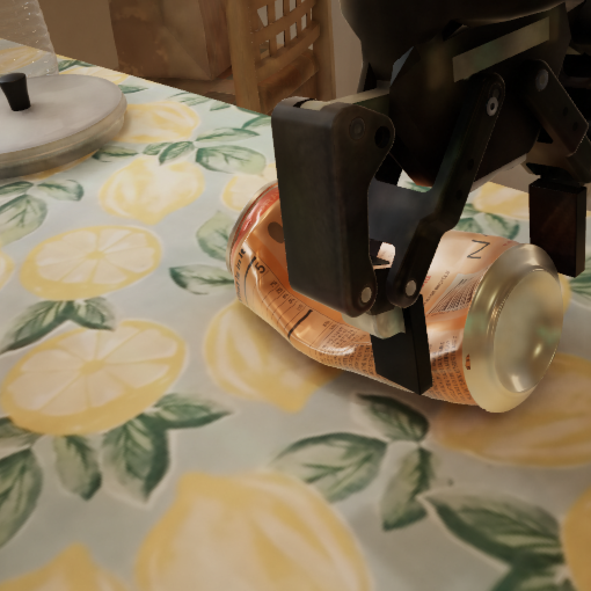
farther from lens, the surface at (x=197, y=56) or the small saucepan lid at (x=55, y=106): the surface at (x=197, y=56)
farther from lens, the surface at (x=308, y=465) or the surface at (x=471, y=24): the surface at (x=308, y=465)
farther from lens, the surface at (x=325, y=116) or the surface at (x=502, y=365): the surface at (x=502, y=365)
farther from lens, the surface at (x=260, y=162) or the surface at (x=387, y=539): the surface at (x=260, y=162)
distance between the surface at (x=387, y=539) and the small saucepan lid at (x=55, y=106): 0.421 m
